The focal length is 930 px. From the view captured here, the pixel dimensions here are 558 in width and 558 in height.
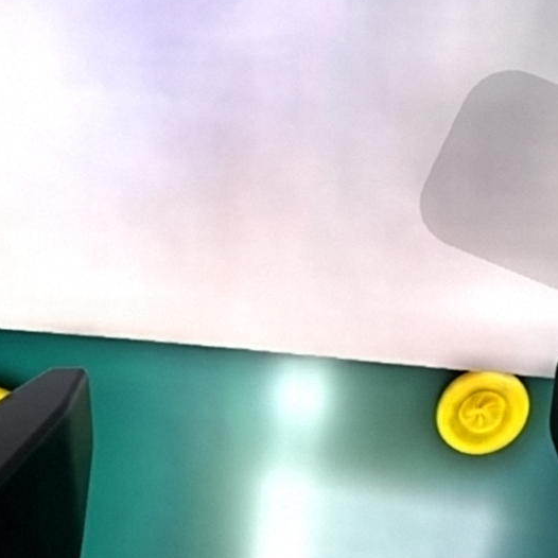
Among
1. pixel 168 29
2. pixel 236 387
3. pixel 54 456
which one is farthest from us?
pixel 236 387

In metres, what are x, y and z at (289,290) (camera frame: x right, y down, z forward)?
(0.002, 0.002, 0.193)

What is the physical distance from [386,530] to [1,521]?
0.506 feet

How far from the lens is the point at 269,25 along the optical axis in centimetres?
17.7

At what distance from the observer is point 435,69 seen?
17.7 cm

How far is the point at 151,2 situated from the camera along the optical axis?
0.18 m

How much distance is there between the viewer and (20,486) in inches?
3.04

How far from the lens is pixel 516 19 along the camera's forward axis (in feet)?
0.57

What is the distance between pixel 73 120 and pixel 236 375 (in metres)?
0.07

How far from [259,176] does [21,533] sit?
118mm

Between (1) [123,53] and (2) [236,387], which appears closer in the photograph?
(1) [123,53]

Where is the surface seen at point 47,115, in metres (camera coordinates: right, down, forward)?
(-0.047, -0.033, 0.186)

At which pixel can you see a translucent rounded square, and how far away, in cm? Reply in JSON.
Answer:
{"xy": [516, 166], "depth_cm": 18.1}

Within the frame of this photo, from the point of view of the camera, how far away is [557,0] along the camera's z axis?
17.2 cm

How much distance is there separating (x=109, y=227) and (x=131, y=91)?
1.12 inches

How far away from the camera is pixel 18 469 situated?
0.251ft

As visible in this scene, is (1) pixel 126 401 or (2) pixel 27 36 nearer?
(2) pixel 27 36

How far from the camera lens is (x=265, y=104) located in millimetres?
182
